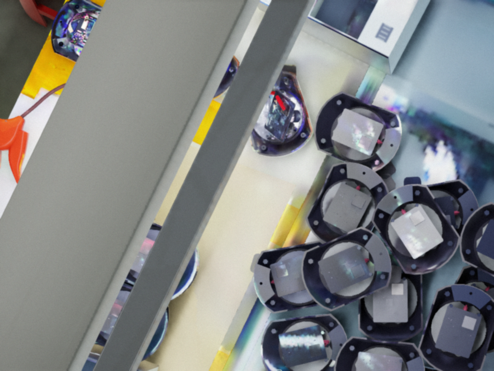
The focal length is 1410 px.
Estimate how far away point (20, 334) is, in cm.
85.4
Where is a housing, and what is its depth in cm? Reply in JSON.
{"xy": [424, 251], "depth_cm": 162.1}
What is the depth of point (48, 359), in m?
0.851
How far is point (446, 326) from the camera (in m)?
1.616
